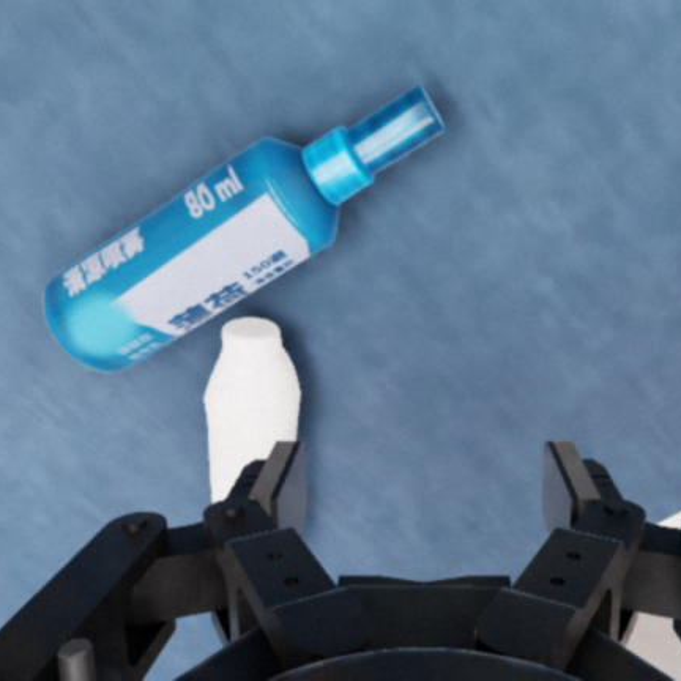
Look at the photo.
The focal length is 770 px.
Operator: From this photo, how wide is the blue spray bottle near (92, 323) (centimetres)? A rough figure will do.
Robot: 4 centimetres
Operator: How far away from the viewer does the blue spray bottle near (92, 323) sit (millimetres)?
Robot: 278 millimetres
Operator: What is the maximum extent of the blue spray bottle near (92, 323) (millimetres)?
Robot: 111 millimetres
